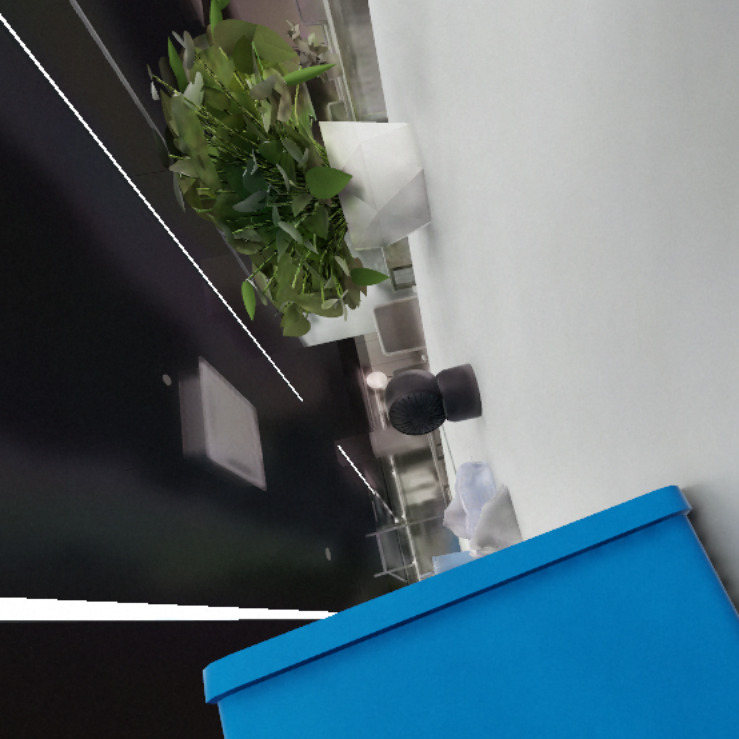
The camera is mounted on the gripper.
How far is the small black desk fan at pixel x=423, y=399 away from the green plant at pixel x=239, y=94, in centimetres? 46.7 centimetres
how far away is the green plant at pixel x=239, y=94 from the camera in this shot
I need it in centimetres. 73.4 centimetres
For this image, determine the depth of the spot at pixel x=670, y=475. I need it in centimetres. 13.7 centimetres
How far is the spot at pixel x=499, y=64 to the spot at pixel x=670, y=475, in centimetres? 24.4 centimetres
Please estimate how far the spot at pixel x=576, y=310 lies from the spot at pixel x=614, y=395. I need it in centimetres. 5.1 centimetres
i need the depth for the small black desk fan at pixel x=423, y=399
I need it in centimetres. 60.0 centimetres
